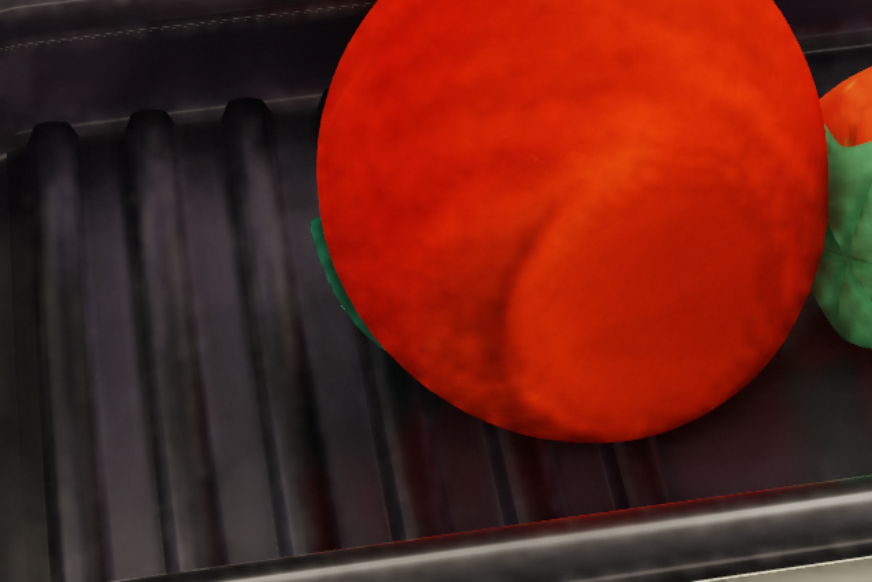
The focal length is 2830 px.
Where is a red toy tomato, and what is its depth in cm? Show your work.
Pixel: (672, 184)
Opposite edges: (317, 142), (828, 192)
Apparent size = √((828 - 317)² + (192 - 142)²) = 513 px
True size ≈ 7.6 cm
Distance from the camera = focal length · true size / apparent size = 2830 · 7.6 / 513 = 41.9 cm
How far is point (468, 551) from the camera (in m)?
0.392
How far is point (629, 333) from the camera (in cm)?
41.1
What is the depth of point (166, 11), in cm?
48.8
